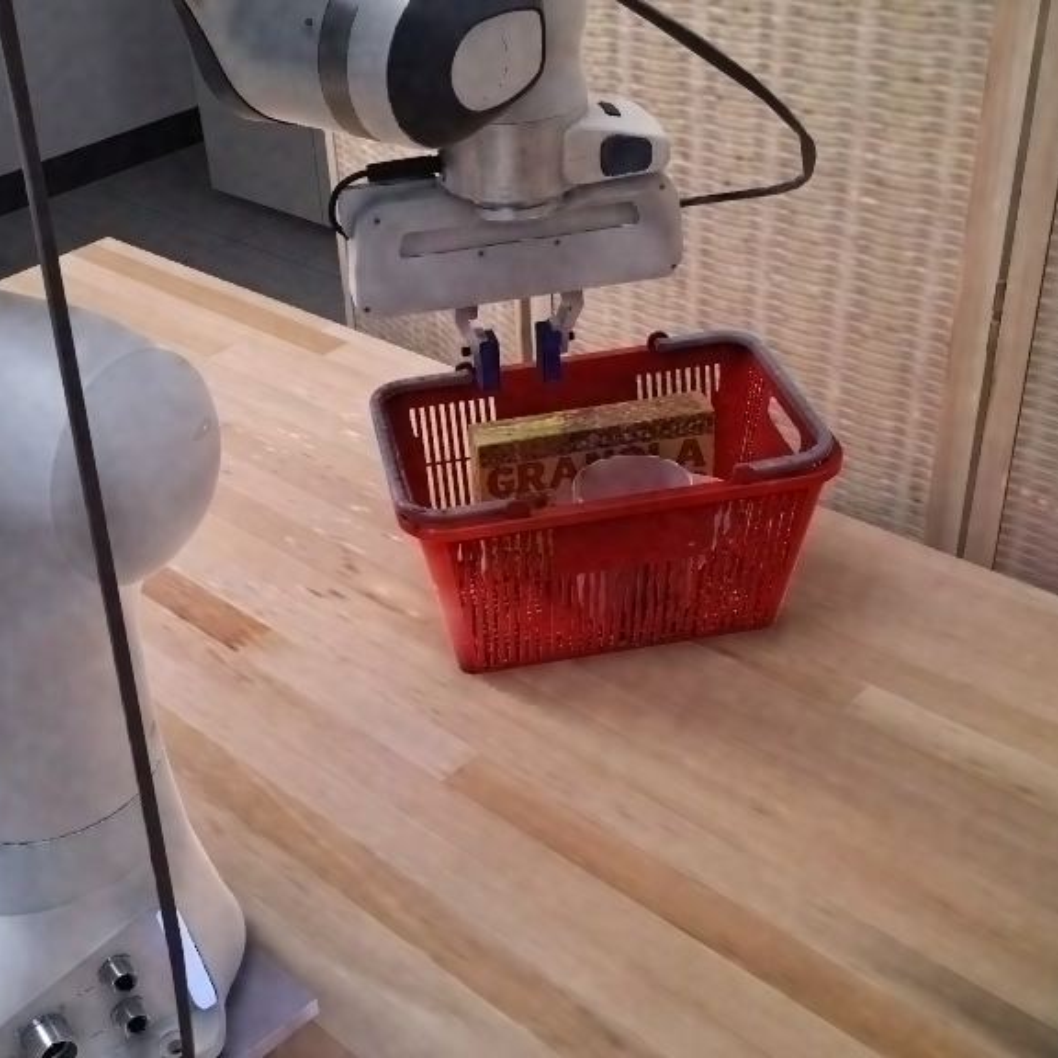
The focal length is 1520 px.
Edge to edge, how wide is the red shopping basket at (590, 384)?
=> 27.3 centimetres
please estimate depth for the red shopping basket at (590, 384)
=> 107.6 centimetres
